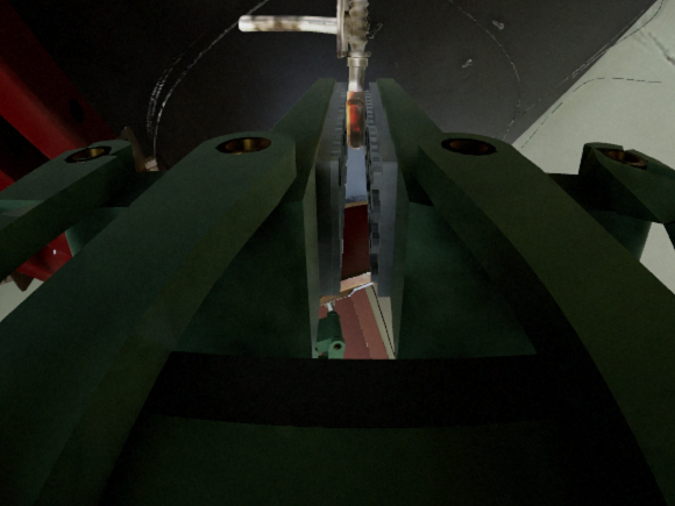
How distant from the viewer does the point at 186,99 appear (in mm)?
209

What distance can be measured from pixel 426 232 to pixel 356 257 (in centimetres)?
46.3

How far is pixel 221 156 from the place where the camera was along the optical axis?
0.043m

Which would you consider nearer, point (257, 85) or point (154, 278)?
point (154, 278)

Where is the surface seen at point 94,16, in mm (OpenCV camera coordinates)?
(-88, -85, 129)

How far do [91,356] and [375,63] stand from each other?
0.804 ft

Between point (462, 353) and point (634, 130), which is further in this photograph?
point (634, 130)

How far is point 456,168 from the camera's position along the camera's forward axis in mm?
39

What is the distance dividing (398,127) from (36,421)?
0.210ft

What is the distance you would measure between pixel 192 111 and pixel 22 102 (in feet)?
0.489

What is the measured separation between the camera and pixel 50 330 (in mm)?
20

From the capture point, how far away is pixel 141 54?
0.161 metres

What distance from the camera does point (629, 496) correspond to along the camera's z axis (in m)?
0.014

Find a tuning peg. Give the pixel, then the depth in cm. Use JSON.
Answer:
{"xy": [348, 22], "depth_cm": 10.9}

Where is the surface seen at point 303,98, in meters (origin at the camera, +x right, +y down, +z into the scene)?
(-0.007, -0.033, 0.090)

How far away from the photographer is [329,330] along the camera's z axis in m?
0.315

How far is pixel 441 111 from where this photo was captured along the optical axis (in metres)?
0.337

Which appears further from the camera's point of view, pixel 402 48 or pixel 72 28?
pixel 402 48
